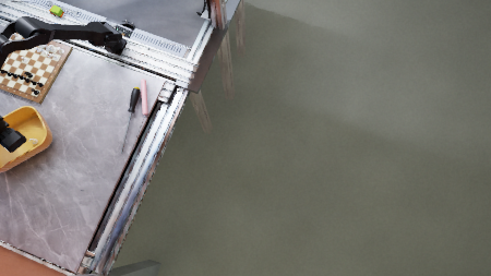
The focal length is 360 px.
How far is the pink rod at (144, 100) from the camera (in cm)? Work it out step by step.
Physical span: about 14.1 cm
Opposite edges: (143, 78), (145, 115)
Span in pixels = sqrt((145 - 143)^2 + (115 - 78)^2) = 37 px
Depth = focal length * physical span / span in pixels = 360 * 14.1 / 37 = 137.2 cm
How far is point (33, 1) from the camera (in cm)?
143.3
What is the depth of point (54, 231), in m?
1.171
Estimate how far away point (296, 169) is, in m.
1.989
